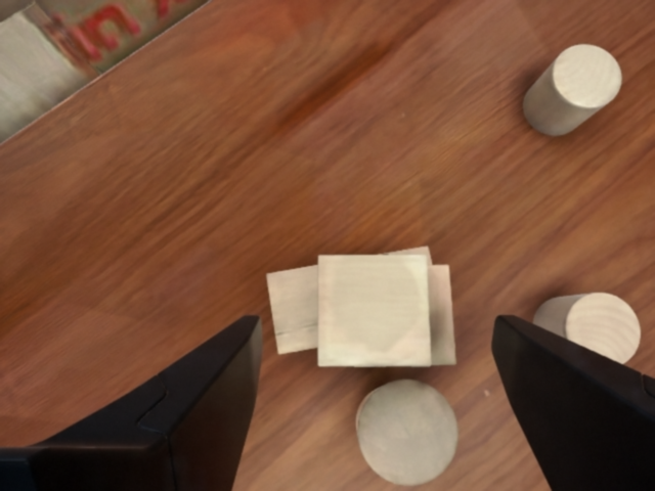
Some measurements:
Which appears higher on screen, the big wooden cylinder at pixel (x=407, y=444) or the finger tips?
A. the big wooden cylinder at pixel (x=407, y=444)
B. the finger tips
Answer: B
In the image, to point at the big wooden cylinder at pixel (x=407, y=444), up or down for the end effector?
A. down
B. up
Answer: A
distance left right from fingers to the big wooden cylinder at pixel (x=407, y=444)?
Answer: right: 1.2 centimeters
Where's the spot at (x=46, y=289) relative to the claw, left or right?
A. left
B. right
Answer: A
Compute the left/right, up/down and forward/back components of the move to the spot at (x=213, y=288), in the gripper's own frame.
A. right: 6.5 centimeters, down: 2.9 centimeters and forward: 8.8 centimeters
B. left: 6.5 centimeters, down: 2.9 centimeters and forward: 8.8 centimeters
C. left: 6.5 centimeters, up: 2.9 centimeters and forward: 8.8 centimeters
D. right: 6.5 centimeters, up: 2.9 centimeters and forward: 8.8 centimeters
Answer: B
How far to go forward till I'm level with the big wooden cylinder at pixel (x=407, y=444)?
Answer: 1.0 centimeters
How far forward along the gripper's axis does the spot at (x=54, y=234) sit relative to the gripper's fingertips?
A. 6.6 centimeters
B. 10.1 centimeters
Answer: B
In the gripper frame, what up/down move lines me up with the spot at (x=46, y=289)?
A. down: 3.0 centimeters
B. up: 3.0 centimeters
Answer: A
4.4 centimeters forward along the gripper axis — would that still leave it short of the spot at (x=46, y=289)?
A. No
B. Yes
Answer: B
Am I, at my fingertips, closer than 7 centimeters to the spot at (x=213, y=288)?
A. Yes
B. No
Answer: B
